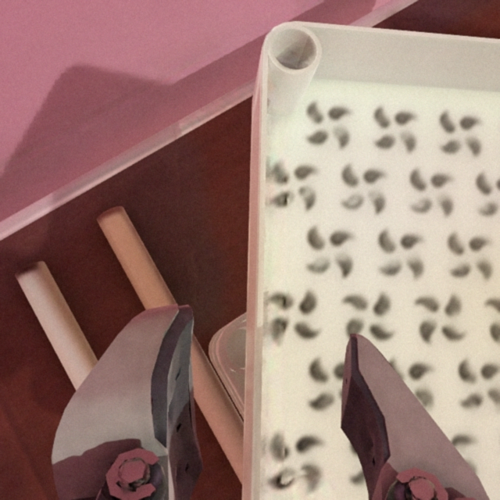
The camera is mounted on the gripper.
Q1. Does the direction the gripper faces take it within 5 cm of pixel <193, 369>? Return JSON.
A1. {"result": false}

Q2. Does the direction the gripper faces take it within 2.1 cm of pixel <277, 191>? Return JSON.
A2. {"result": true}

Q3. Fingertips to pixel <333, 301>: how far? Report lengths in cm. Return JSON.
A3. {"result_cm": 4.5}

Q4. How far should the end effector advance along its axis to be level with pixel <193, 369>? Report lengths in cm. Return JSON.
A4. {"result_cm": 6.7}

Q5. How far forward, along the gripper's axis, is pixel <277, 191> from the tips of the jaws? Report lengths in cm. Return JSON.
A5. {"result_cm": 6.2}

